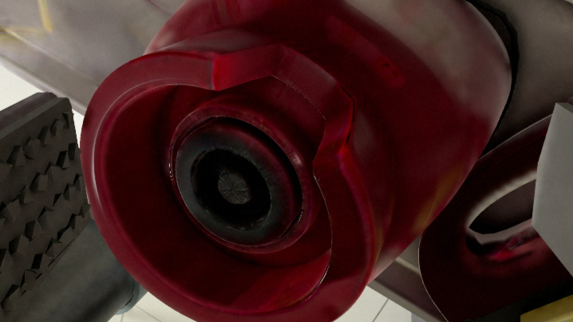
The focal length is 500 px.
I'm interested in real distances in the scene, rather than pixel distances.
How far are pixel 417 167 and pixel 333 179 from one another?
47 mm

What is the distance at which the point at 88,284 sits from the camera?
0.585 metres

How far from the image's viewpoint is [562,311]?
283 millimetres

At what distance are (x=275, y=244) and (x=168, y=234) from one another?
0.168ft

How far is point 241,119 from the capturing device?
180mm

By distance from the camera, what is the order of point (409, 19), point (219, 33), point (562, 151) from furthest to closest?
point (409, 19), point (219, 33), point (562, 151)

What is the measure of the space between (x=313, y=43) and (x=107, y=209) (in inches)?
4.14

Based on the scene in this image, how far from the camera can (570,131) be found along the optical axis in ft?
0.256

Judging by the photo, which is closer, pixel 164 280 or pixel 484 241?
pixel 164 280

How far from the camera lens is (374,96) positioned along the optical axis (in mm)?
175

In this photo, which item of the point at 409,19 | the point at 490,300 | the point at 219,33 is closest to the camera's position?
the point at 219,33

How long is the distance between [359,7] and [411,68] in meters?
0.032

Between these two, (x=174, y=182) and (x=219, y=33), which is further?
(x=174, y=182)

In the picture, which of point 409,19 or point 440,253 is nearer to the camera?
point 409,19

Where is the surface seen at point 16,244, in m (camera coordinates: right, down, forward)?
(-0.038, 0.012, 0.071)

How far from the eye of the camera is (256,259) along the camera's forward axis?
0.224 m

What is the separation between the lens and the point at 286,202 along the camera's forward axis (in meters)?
0.184

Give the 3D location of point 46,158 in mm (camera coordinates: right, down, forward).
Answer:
(-38, -1, 80)

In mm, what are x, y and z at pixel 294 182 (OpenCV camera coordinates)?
(3, 8, 183)

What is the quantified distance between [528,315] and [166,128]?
9.53 inches

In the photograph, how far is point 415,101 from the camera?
0.577ft

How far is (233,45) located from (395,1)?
87mm

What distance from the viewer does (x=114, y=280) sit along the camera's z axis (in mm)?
616
